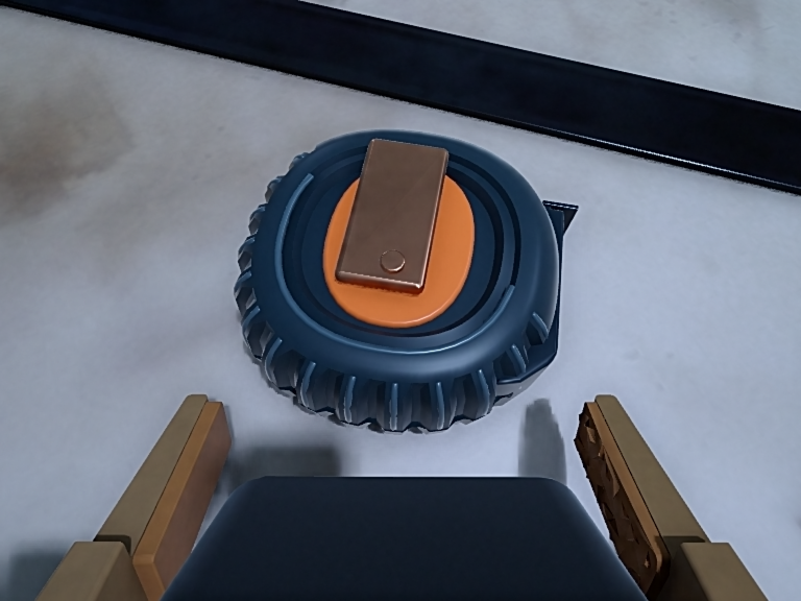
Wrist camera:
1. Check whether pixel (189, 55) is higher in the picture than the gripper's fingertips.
yes
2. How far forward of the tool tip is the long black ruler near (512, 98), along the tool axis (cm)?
9.7 cm
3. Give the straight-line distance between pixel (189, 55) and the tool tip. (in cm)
15.0 cm
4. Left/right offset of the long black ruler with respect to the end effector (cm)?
right by 3.6 cm
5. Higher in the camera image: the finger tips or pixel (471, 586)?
the finger tips
